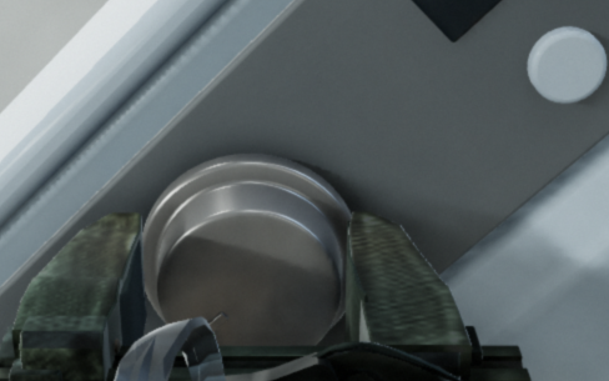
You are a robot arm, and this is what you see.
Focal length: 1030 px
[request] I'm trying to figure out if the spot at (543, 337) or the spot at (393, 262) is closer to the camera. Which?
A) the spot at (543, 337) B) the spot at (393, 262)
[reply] B
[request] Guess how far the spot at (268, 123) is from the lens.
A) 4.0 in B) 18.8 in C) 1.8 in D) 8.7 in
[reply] D
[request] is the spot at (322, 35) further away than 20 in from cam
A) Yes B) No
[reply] B
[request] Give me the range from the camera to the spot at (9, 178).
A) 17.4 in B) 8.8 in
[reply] B
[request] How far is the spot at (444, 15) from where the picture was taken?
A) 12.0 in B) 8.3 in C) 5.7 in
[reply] B
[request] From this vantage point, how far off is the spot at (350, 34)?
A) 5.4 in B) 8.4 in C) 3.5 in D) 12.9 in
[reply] B
